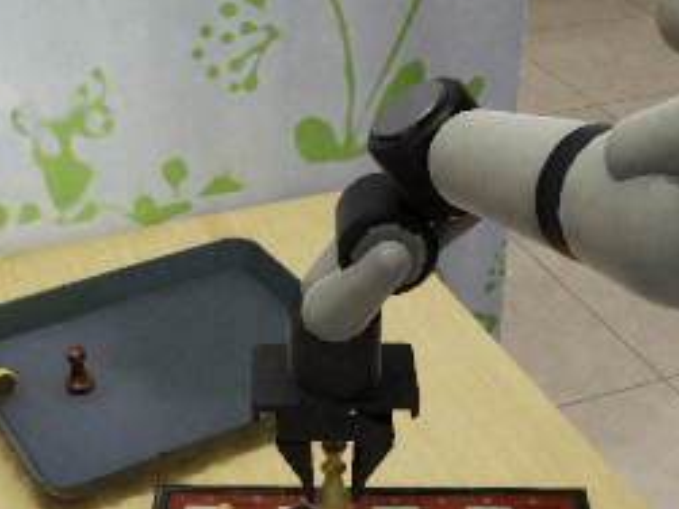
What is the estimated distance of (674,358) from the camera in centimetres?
244.2

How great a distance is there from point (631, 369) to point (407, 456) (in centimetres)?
148.8

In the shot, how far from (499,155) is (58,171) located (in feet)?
2.58

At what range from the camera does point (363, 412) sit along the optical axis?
772 millimetres

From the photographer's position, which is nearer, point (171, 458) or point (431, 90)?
point (431, 90)

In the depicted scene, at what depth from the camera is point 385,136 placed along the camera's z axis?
677mm

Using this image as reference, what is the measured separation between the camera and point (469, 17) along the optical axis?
4.555 feet

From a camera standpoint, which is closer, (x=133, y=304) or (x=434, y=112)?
(x=434, y=112)

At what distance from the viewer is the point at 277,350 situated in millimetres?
791

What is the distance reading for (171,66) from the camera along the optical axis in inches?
50.74

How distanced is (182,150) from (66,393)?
34.8 centimetres

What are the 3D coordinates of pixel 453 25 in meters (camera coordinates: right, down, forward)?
(0.126, -0.252, 1.384)

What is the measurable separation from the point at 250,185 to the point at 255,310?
22.5 centimetres

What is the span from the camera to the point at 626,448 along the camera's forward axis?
2200 millimetres

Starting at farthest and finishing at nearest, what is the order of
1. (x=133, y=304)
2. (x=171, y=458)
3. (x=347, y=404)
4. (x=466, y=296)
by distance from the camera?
(x=466, y=296) > (x=133, y=304) > (x=171, y=458) > (x=347, y=404)

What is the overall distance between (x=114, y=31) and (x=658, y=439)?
137.5 cm

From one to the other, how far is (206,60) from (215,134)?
8.4cm

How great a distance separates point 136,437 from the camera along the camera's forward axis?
40.81 inches

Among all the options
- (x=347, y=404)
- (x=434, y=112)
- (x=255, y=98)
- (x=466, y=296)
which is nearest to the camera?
(x=434, y=112)

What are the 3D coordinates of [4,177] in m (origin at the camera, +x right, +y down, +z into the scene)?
(-0.332, -0.076, 1.253)

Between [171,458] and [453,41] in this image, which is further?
[453,41]

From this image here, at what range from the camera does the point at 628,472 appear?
2141 millimetres

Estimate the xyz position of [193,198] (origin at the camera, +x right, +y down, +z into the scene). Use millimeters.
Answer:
(-159, -60, 1372)
